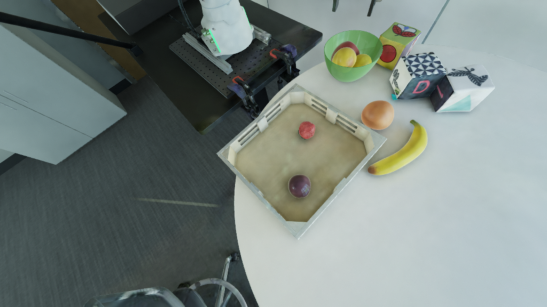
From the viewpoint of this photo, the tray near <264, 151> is 51 centimetres away.
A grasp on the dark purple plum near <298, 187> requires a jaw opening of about 5 centimetres.
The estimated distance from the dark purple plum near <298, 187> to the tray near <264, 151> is 16 centimetres.
